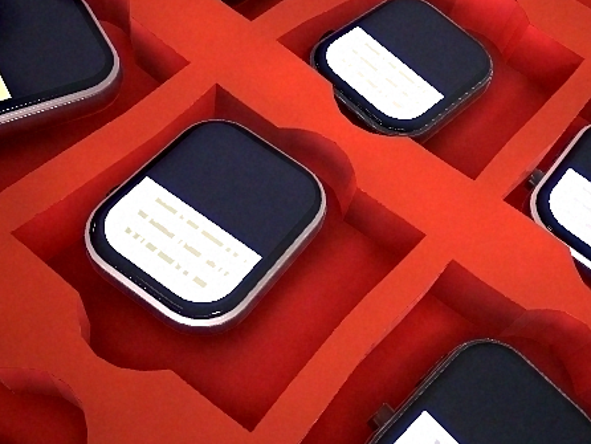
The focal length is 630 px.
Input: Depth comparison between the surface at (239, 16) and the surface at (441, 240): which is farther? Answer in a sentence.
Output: Given the surface at (239, 16) and the surface at (441, 240), the farther one from the lens is the surface at (239, 16).
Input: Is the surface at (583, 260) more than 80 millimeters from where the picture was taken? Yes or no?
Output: yes
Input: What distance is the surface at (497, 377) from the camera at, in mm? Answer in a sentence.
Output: The distance from the camera to the surface at (497, 377) is 137 millimeters.
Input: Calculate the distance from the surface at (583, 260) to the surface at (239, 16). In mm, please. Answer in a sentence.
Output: Going straight from the surface at (583, 260) to the surface at (239, 16) covers 111 millimeters.
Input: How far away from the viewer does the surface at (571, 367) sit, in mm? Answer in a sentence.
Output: The depth of the surface at (571, 367) is 151 millimeters.
